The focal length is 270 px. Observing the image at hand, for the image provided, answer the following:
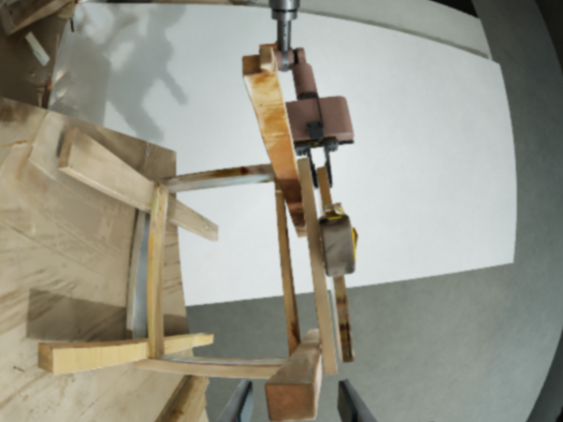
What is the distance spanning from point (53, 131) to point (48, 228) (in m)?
0.107

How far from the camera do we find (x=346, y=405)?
11.5 cm

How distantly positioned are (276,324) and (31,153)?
5.152ft

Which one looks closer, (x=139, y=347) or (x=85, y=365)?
(x=85, y=365)

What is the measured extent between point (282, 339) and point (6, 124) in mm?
1673

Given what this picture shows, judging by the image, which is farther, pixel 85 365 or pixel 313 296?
pixel 313 296

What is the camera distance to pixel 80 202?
10.59 inches

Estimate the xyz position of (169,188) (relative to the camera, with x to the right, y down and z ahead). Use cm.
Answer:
(-18.7, -3.9, 42.3)

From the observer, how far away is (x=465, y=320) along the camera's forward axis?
1.417 meters

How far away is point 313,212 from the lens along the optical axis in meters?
0.343

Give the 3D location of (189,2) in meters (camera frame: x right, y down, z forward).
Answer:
(-0.493, -1.110, 1.081)

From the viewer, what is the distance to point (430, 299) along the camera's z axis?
4.738ft

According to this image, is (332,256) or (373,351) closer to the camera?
(332,256)

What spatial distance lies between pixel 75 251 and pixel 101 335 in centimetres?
11.9

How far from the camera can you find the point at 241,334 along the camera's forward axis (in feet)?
5.156

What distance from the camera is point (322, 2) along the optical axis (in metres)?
1.230

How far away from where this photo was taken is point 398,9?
1279 millimetres

